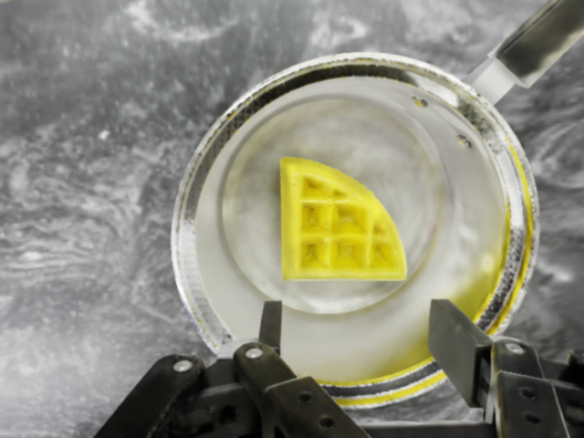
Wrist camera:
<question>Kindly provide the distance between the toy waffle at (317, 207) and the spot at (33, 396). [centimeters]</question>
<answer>25.8</answer>
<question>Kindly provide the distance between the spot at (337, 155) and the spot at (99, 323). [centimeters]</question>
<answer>20.9</answer>
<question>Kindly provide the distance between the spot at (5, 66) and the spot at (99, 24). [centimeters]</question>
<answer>6.6</answer>
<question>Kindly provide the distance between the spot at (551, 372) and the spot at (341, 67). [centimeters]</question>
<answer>14.3</answer>
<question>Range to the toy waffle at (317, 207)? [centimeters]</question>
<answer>26.4</answer>
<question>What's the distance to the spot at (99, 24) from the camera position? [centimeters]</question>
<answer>26.9</answer>
